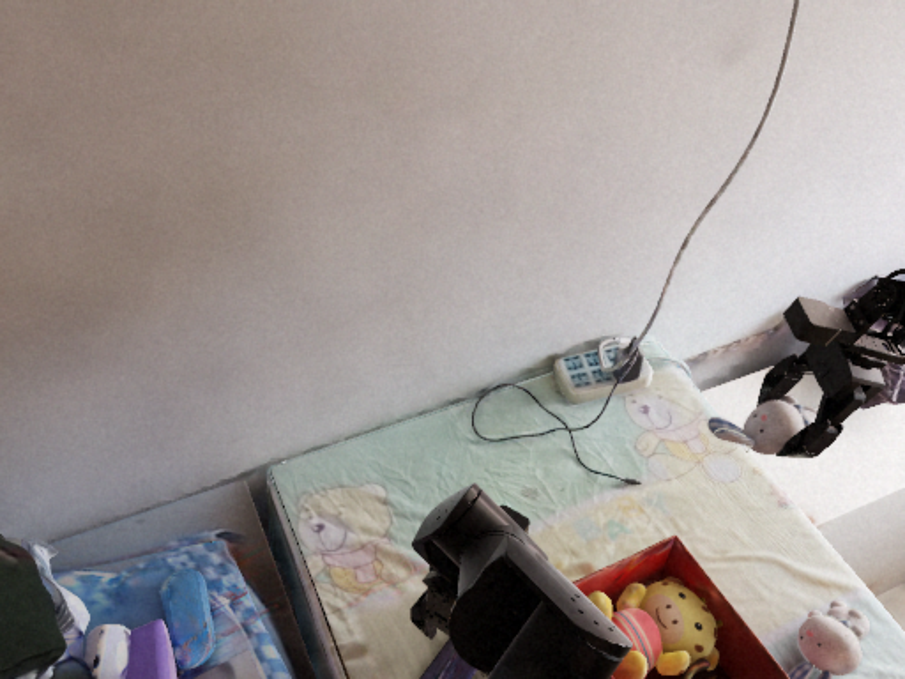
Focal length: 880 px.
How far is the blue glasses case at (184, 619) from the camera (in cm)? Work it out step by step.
Physical span ~ 5.8 cm
Opposite edges: (168, 623), (210, 613)
Span in pixels = sqrt((210 - 168)**2 + (623 - 613)**2) = 43 px
Distance = focal length * physical span / span in pixels = 880 * 5.8 / 43 = 118.7 cm
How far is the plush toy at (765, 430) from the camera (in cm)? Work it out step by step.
Physical span ~ 7.0 cm
Opposite edges: (758, 404), (773, 456)
Span in pixels = sqrt((773 - 758)**2 + (456 - 404)**2) = 54 px
Distance = focal length * physical span / span in pixels = 880 * 7.0 / 54 = 114.1 cm
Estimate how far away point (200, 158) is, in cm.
104.4
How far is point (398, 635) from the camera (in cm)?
124.7
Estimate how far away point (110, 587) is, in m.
1.293
